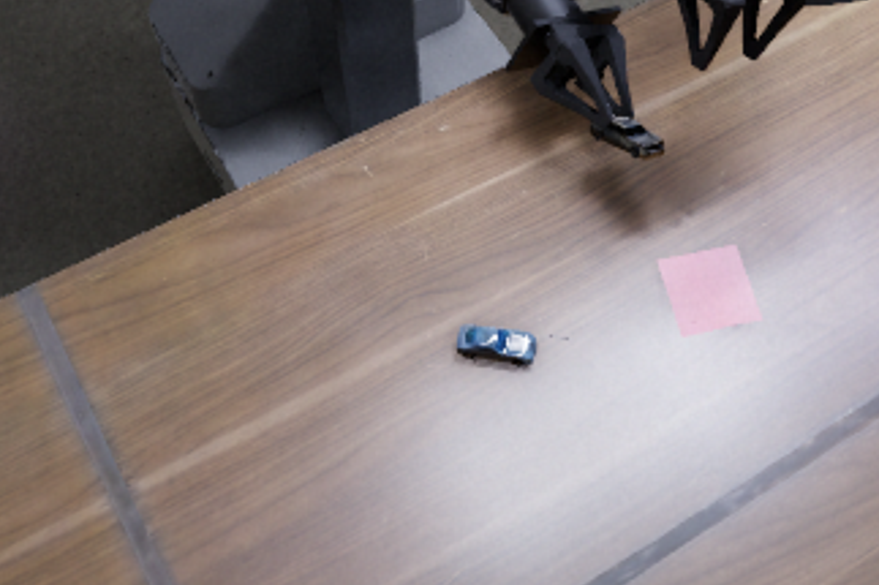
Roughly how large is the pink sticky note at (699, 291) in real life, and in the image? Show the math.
Physical span ≈ 7.5 cm
Edges: (669, 298), (748, 281)
Span in the image = √((748 - 669)² + (298 - 281)²) = 81 px
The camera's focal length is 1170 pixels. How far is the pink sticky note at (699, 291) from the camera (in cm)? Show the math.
Distance from the camera = focal length × physical span / span in the image = 1170 × 7.5 / 81 = 108.3 cm
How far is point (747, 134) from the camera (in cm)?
113.9
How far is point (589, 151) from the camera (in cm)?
112.4
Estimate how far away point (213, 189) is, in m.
2.101
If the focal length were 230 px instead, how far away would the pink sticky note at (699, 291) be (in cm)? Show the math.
Distance from the camera = focal length × physical span / span in the image = 230 × 7.5 / 81 = 21.3 cm
